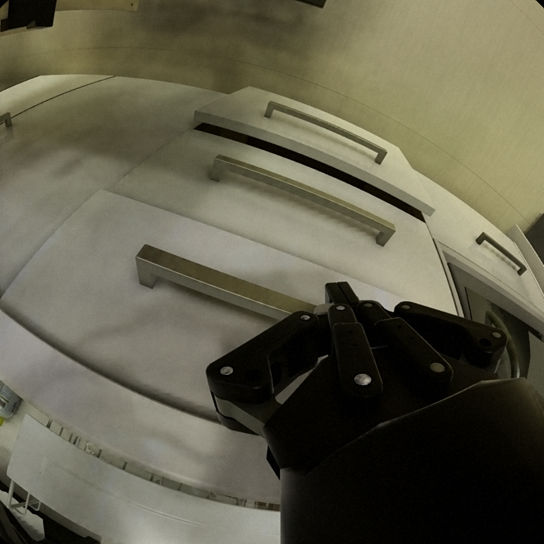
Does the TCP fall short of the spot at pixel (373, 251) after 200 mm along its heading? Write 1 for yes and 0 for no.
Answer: 0
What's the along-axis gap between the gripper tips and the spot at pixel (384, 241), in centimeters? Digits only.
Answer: 15.7
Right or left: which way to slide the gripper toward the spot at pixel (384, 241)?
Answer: right
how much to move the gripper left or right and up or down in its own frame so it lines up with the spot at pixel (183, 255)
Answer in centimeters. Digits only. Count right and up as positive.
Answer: -11.5, 1.7
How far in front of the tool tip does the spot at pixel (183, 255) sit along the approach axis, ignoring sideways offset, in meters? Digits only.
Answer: 0.040
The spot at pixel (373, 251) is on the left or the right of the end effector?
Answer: right
